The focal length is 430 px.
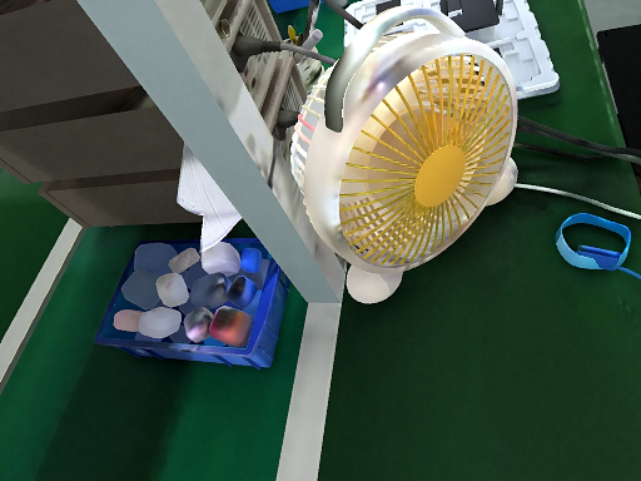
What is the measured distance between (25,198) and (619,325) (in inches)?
35.81

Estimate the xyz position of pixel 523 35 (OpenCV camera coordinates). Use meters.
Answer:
(0.282, -0.284, 0.599)

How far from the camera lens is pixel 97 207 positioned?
0.605m

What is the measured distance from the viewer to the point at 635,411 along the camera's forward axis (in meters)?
0.345

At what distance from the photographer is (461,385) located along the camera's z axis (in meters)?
0.394

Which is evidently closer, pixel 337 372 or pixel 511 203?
pixel 337 372

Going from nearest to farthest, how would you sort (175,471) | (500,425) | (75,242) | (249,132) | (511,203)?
(249,132) → (500,425) → (175,471) → (511,203) → (75,242)

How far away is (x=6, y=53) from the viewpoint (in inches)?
15.63

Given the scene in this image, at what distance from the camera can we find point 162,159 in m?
0.488

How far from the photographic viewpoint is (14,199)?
0.796 meters

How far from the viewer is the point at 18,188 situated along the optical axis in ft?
2.670

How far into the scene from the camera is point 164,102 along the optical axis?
26.1 centimetres

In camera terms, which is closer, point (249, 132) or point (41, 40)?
point (249, 132)

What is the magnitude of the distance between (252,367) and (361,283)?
0.509 ft

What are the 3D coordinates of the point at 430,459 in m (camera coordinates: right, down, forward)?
(0.094, 0.187, 0.370)

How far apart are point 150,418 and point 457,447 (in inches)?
12.63

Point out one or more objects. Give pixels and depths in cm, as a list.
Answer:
- cream fan (397,103): 35.7 cm
- black cable (548,152): 48.7 cm

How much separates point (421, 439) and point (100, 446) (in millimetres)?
346
